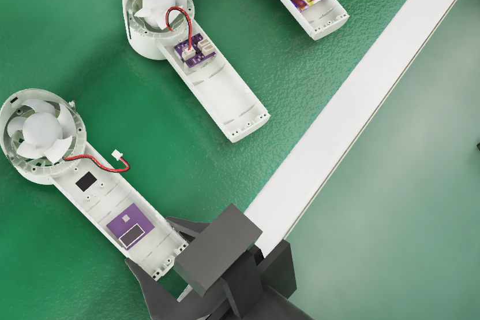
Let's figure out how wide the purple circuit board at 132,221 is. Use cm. About 2.9cm across.
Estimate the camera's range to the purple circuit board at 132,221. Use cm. It's about 38.1cm away.
